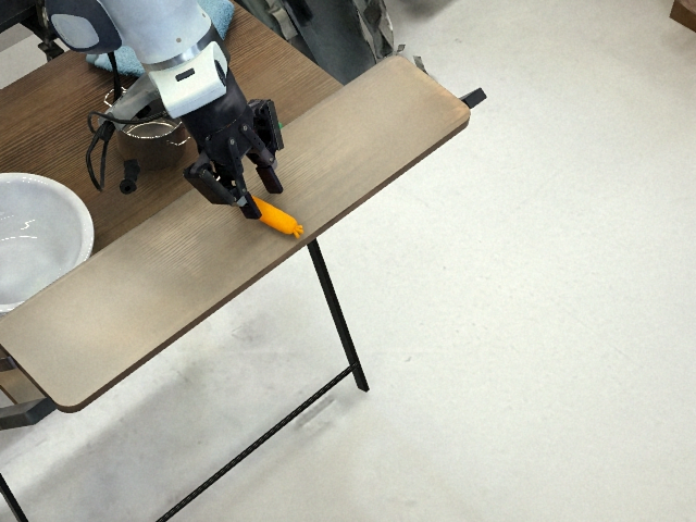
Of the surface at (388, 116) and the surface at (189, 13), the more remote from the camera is the surface at (388, 116).
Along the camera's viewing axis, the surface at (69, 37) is 1.42 m out.
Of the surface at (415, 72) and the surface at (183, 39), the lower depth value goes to the surface at (183, 39).
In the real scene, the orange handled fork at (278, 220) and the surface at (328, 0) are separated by 1.15 m, point to point.
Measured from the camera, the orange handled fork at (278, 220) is 1.51 m away.
